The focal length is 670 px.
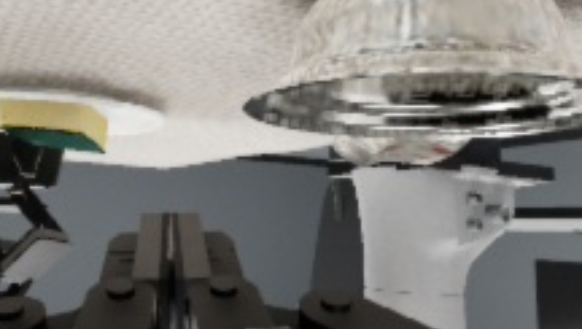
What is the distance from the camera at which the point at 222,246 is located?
0.147 meters

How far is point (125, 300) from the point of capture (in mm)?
112

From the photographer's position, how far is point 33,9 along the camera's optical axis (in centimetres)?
27.4

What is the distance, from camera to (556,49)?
22.3 cm

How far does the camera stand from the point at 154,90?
17.44 inches

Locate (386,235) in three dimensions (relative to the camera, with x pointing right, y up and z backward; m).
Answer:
(0.104, -0.079, -0.803)

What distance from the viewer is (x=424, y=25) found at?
8.37 inches

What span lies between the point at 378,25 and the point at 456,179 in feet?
1.981

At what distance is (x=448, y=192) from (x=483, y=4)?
0.585m

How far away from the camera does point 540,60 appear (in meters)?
0.210

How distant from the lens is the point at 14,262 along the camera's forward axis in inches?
13.36

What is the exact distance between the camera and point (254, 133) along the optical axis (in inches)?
24.12

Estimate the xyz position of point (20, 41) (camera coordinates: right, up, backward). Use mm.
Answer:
(-140, 63, -325)

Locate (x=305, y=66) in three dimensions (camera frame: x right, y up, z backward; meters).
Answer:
(0.004, 0.034, -0.232)
